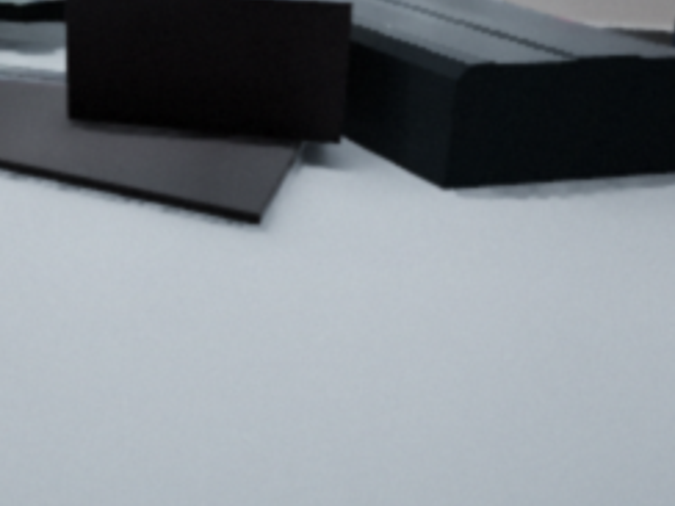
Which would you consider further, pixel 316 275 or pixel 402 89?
pixel 402 89

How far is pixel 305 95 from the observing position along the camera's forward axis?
0.50m

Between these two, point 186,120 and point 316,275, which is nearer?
point 316,275

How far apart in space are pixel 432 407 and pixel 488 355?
0.128 feet

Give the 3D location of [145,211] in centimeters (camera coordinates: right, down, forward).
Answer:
(-7.5, -1.6, 42.9)

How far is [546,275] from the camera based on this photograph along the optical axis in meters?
0.40

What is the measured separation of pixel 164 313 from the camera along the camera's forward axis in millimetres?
345

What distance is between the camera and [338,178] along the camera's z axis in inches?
19.07

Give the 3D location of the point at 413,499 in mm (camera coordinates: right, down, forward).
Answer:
(18, 58, 263)

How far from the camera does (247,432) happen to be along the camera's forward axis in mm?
284

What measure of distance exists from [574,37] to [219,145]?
16.8 centimetres

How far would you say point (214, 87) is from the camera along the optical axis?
0.50 metres

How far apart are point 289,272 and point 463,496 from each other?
136mm

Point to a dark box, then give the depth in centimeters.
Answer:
(250, 29), 49.1 centimeters

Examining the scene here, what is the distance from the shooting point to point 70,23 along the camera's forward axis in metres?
0.50

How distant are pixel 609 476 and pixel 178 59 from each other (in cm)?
29.6

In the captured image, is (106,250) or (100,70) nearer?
(106,250)

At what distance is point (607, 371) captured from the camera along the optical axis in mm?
333
